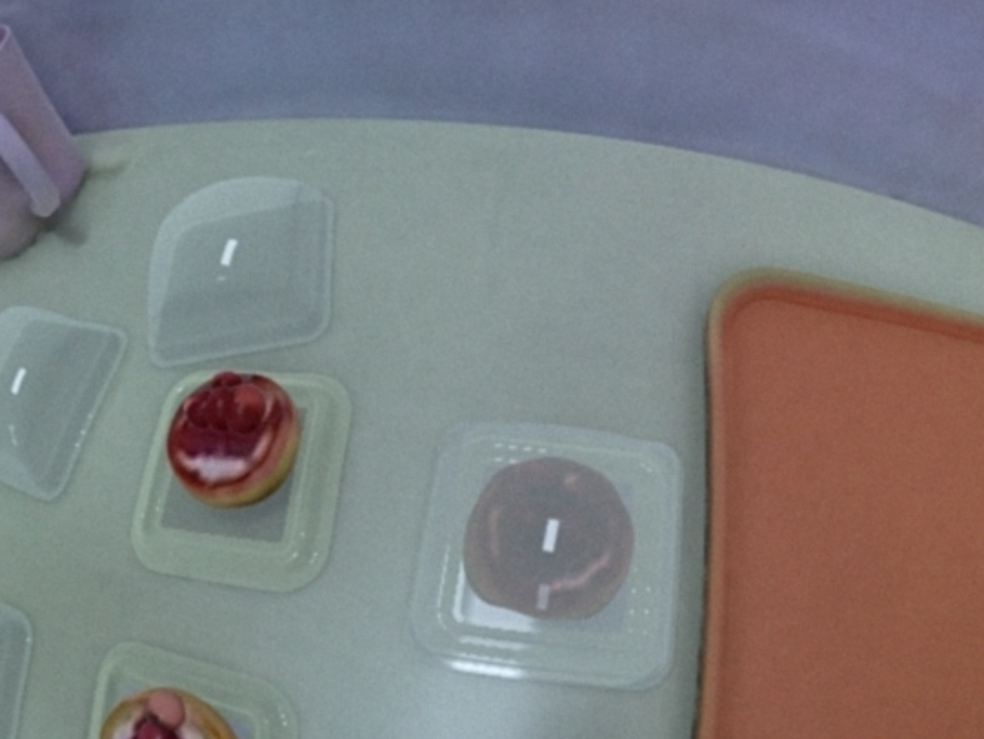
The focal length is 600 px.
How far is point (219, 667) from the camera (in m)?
0.15
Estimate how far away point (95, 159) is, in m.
0.25
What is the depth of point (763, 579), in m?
0.16
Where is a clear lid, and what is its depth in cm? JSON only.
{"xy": [602, 525], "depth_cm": 13.2}
